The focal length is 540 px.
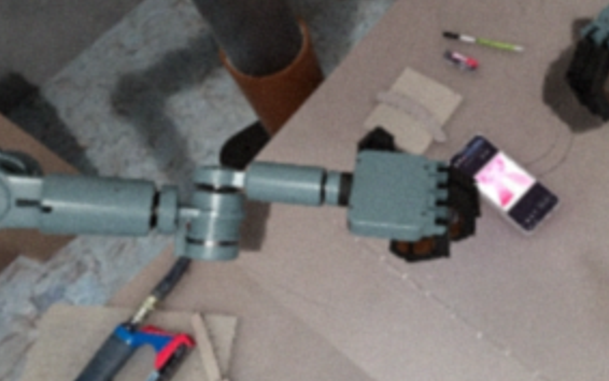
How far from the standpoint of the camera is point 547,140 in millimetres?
775

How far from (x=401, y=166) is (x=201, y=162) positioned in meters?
1.332

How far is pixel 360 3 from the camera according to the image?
1993mm

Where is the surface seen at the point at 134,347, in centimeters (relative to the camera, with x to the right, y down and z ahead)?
(-22.8, 21.5, 82.4)

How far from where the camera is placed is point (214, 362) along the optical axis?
2.627ft

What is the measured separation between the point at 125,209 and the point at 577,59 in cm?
53.4

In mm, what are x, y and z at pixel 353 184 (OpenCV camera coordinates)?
(63, -9, 636)

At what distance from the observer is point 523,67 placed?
2.715ft

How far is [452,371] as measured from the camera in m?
0.699

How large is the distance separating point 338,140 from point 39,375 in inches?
21.49

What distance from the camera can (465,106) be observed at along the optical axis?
2.715 feet

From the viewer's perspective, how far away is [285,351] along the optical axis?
31.18 inches

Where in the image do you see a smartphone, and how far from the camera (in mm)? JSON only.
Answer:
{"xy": [511, 188], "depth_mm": 749}

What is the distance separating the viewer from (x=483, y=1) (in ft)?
2.926
